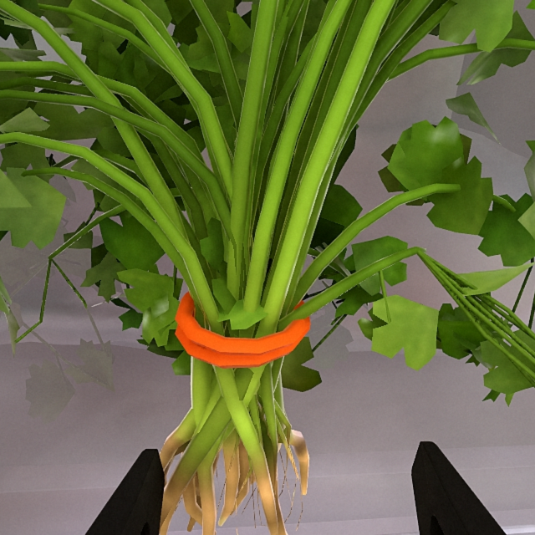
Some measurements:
Which lies nearer to the arm's fingertips, point column 343, row 294 or point column 263, row 171?
A. point column 343, row 294 B. point column 263, row 171
A
